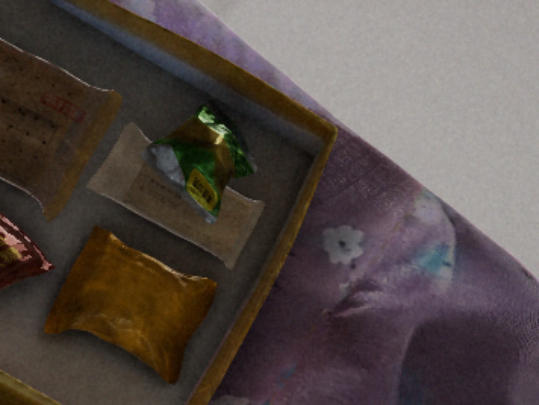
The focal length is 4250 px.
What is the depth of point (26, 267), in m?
2.279
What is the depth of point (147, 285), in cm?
228.6
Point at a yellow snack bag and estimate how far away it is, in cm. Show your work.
Location: (97, 296)
Edge pixels: (68, 277), (193, 333)
Size in pixels = √((193 − 68)² + (333 − 277)²) = 137 px
True size ≈ 7.4 cm
Depth = focal length × true size / size in pixels = 4250 × 7.4 / 137 = 229.6 cm
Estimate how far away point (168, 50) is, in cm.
232.9
